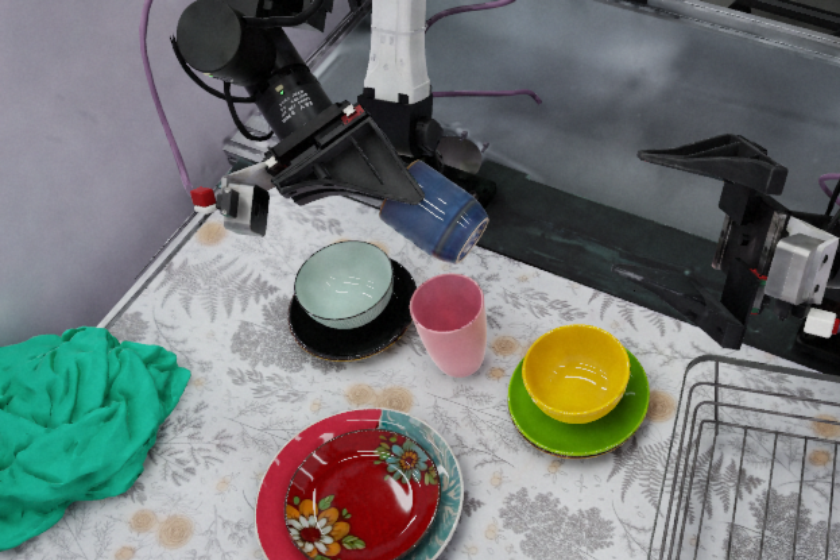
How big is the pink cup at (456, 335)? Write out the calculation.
Actual size: about 11.8 cm
Edges: (437, 275), (470, 375)
Size in pixels = sqrt((470 - 437)^2 + (375 - 275)^2) = 105 px
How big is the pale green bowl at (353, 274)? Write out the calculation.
Actual size: about 11.7 cm
Edges: (293, 284), (393, 284)
Size in pixels = 393 - 293 = 100 px
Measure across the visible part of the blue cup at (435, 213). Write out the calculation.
Actual size: about 6.4 cm
Edges: (414, 244), (456, 184)
Size in pixels = sqrt((456 - 414)^2 + (244 - 184)^2) = 73 px
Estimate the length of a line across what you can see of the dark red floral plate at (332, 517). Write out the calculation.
Actual size: about 16.2 cm
Edges: (284, 501), (440, 501)
Size in pixels = 440 - 284 = 156 px
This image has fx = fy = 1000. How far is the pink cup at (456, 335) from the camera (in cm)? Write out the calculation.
Depth = focal length * actual size / size in pixels = 1000 * 11.8 / 105 = 112.4 cm
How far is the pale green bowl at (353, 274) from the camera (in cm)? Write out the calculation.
Depth = focal length * actual size / size in pixels = 1000 * 11.7 / 100 = 117.0 cm
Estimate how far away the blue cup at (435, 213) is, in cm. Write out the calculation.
Depth = focal length * actual size / size in pixels = 1000 * 6.4 / 73 = 87.7 cm
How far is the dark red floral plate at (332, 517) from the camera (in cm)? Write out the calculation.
Depth = focal length * actual size / size in pixels = 1000 * 16.2 / 156 = 103.8 cm
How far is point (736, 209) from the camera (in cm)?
79.0
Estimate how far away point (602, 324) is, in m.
1.140
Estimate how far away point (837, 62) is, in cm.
134.2
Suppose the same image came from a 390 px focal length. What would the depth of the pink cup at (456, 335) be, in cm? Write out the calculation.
Depth = focal length * actual size / size in pixels = 390 * 11.8 / 105 = 43.8 cm
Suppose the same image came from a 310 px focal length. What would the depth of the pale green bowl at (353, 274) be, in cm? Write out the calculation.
Depth = focal length * actual size / size in pixels = 310 * 11.7 / 100 = 36.3 cm
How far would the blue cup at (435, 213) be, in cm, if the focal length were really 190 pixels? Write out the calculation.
Depth = focal length * actual size / size in pixels = 190 * 6.4 / 73 = 16.7 cm
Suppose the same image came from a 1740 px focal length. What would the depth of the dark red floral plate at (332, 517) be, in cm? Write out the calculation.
Depth = focal length * actual size / size in pixels = 1740 * 16.2 / 156 = 180.7 cm
